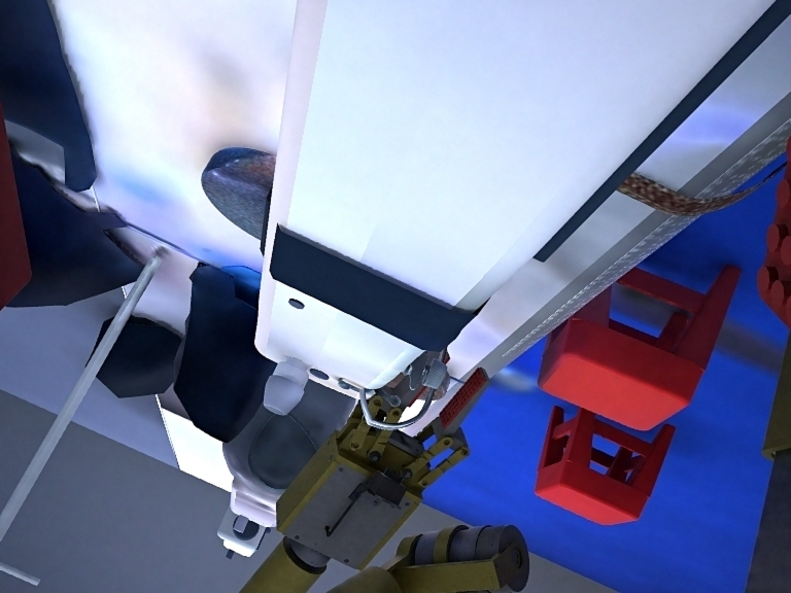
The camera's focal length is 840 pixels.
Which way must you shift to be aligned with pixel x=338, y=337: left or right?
Left.
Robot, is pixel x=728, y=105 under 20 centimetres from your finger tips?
No.
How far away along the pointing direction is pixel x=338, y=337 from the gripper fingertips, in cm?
27 centimetres.
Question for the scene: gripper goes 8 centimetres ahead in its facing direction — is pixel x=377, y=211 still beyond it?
Yes.
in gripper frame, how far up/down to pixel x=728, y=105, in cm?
8 centimetres down.
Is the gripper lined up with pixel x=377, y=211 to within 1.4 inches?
No.
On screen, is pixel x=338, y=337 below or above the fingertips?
Below.
